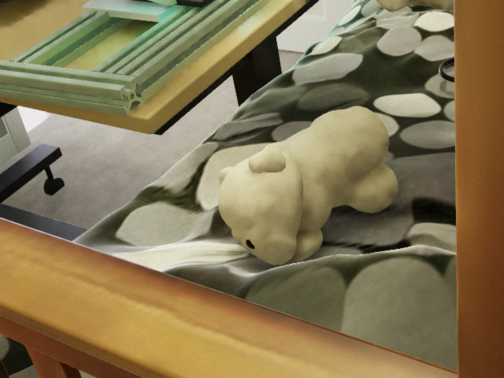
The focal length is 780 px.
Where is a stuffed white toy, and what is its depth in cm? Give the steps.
Location: (342, 169)
Edge pixels: (231, 231), (389, 145)
Size in pixels = √((389 - 231)² + (231 - 145)²) = 180 px
True size ≈ 14.9 cm
Distance from the camera = focal length × true size / size in pixels = 780 × 14.9 / 180 = 64.6 cm
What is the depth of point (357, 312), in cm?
50.3
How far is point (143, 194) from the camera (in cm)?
79.1
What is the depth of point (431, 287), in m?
0.499
